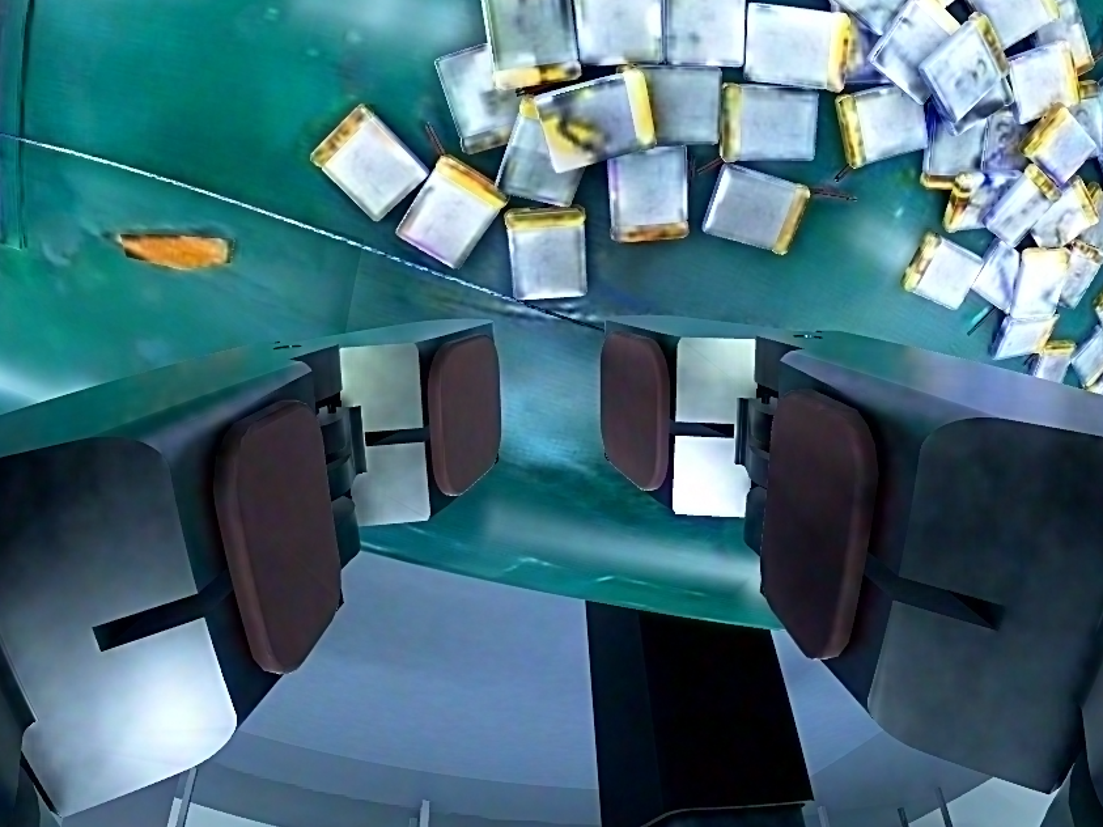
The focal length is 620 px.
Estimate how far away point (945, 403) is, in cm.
4.8
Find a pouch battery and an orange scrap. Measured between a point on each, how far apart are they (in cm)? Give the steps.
Pouch battery: pixel (547, 251), depth ≈ 15.5 cm
Orange scrap: pixel (186, 253), depth ≈ 15.0 cm
Offset across the image ≈ 10.4 cm
Depth offset = 15.5 − 15.0 = 0.5 cm
Total distance = √(offset across the image² + depth offset²) = √(10.4² + 0.5²) = 10.4 cm
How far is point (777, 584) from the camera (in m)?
0.073
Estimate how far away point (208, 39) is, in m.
0.118
